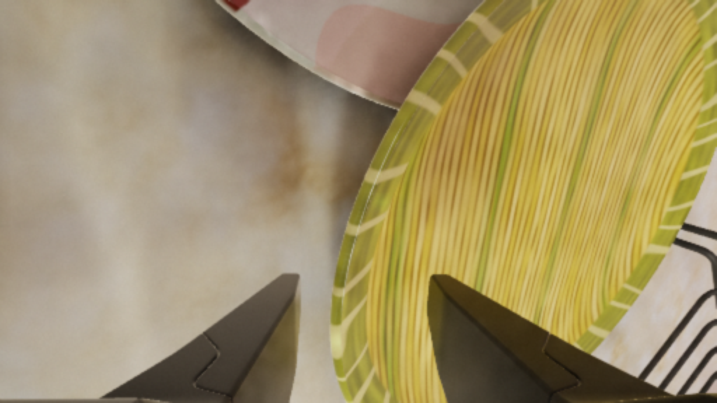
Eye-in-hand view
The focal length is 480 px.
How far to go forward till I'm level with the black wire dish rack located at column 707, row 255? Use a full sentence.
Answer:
Counting only the direction the gripper points, the black wire dish rack located at column 707, row 255 is ahead of the jaw tips by 0.101 meters.
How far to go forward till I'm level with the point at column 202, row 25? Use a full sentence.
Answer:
Counting only the direction the gripper points, the point at column 202, row 25 is ahead of the jaw tips by 0.014 meters.
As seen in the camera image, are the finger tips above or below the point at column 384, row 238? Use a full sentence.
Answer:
In the camera image, the finger tips are below the point at column 384, row 238.
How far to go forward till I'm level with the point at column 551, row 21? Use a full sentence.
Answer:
Counting only the direction the gripper points, the point at column 551, row 21 is ahead of the jaw tips by 0.028 meters.
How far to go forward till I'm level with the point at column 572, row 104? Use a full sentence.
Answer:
Counting only the direction the gripper points, the point at column 572, row 104 is ahead of the jaw tips by 0.045 meters.
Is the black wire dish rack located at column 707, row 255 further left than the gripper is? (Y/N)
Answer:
N
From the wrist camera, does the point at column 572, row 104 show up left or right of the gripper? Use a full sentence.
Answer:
From the hand's current position, the point at column 572, row 104 is to the right.
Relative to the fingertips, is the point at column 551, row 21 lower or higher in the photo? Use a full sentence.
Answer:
The point at column 551, row 21 is higher in the photo.
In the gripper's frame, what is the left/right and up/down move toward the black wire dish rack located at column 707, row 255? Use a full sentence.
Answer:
Aligning the claw with the black wire dish rack located at column 707, row 255 in the end effector's frame takes 0.170 meters to the right and 0.042 meters down.
